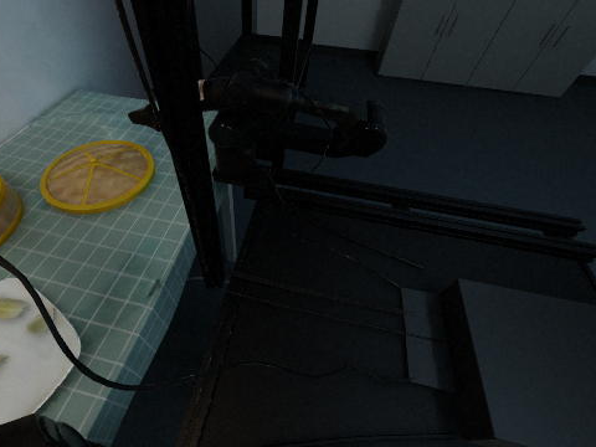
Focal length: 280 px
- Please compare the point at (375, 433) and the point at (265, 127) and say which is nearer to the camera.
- the point at (375, 433)
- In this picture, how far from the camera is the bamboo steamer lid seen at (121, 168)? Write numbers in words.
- six hundred twenty-six millimetres
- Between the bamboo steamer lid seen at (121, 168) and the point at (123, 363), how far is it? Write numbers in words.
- four hundred forty-two millimetres
